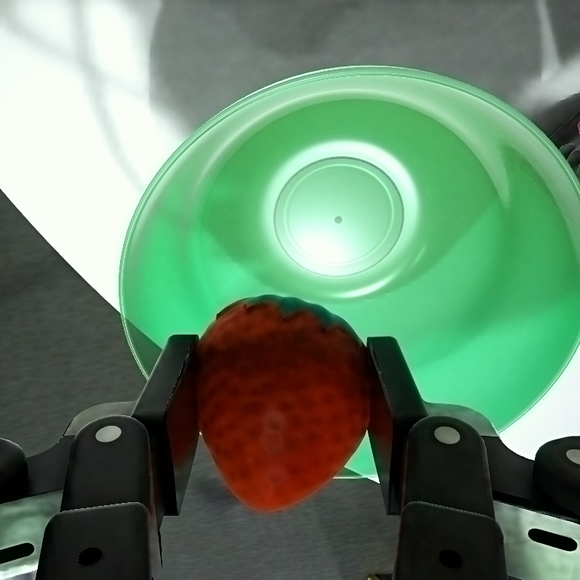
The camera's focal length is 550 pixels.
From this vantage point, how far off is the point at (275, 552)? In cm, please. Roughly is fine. Maybe 156 centimetres.
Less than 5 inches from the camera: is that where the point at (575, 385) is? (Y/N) N
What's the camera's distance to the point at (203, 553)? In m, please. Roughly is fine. 1.57 metres.
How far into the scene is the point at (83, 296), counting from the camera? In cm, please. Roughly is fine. 115 centimetres from the camera.
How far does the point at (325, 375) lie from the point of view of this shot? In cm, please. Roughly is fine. Roughly 11 centimetres.
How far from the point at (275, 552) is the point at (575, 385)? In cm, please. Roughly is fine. About 146 centimetres.
